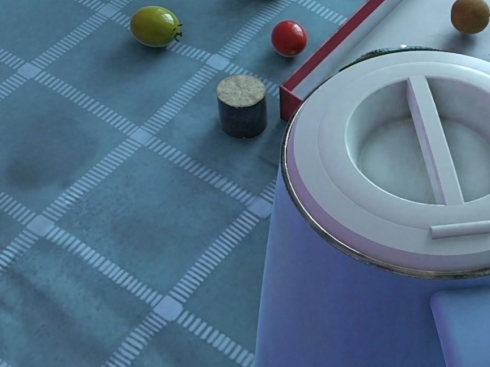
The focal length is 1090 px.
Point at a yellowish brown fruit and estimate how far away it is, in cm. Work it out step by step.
Position in the image: (465, 11)
Edges: (456, 29), (484, 0)
Apparent span = sqrt((484 - 456)^2 + (29 - 0)^2) = 40 px
True span ≈ 2.9 cm
Distance = focal length * true span / apparent span = 1090 * 2.9 / 40 = 79.0 cm
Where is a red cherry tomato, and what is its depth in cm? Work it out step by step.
Position in the image: (289, 38)
Edges: (271, 38), (307, 38)
Apparent span = 307 - 271 = 36 px
True span ≈ 2.6 cm
Distance = focal length * true span / apparent span = 1090 * 2.6 / 36 = 78.7 cm
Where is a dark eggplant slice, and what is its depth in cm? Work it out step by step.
Position in the image: (243, 101)
Edges: (239, 74), (244, 138)
Apparent span = sqrt((244 - 239)^2 + (138 - 74)^2) = 64 px
True span ≈ 4.3 cm
Distance = focal length * true span / apparent span = 1090 * 4.3 / 64 = 73.2 cm
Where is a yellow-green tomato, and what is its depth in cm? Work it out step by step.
Position in the image: (156, 18)
Edges: (130, 26), (179, 26)
Apparent span = 179 - 130 = 49 px
True span ≈ 3.5 cm
Distance = focal length * true span / apparent span = 1090 * 3.5 / 49 = 77.9 cm
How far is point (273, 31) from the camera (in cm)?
77.3
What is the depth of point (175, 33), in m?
0.779
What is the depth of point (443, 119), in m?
0.453
